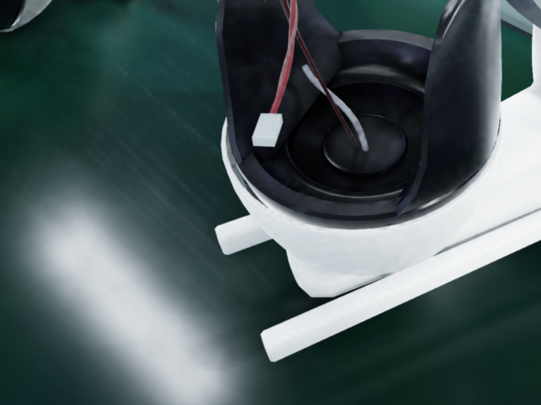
Where along the depth axis is the spot at pixel (192, 404), counting from the camera? Measure in cm.
=> 31.3 centimeters.
Now find how far the spot at pixel (127, 332) is from the spot at pixel (153, 339). Measure in cm.
=> 1.2 centimeters.
Checking: how far is the spot at pixel (127, 332) from my camera right now? Measure in cm.
=> 33.8 centimeters.
How far into the scene is the spot at pixel (210, 192), counting from the camera? Measure in cm.
=> 38.1 centimeters.
Tell me how far into the scene the spot at pixel (247, 252) sits, measured from the camera. Measure in cm.
=> 35.5 centimeters.
the depth at the spot at pixel (153, 339)? Measure in cm.
=> 33.4 centimeters.
Work out how far the spot at pixel (480, 195) is from the camera's viewpoint. Measure in cm.
=> 25.4 centimeters.
